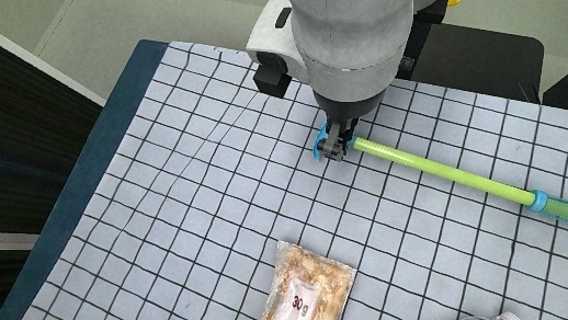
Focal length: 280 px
<question>Pixel (333, 87) and pixel (297, 8): which of them is farther from the lens?
(1) pixel (333, 87) (2) pixel (297, 8)</question>
<answer>1</answer>
<question>Which is nearest the camera out of pixel (381, 9) and pixel (273, 286)?
(1) pixel (381, 9) (2) pixel (273, 286)</question>
<answer>1</answer>
<question>please estimate depth for pixel (332, 149)
(1) 20.3 cm (2) 9.5 cm (3) 29.8 cm (4) 13.9 cm</question>
<answer>3</answer>
<question>Which has more distance from the camera: pixel (298, 27) or pixel (338, 144)?
(1) pixel (298, 27) (2) pixel (338, 144)</question>
<answer>2</answer>
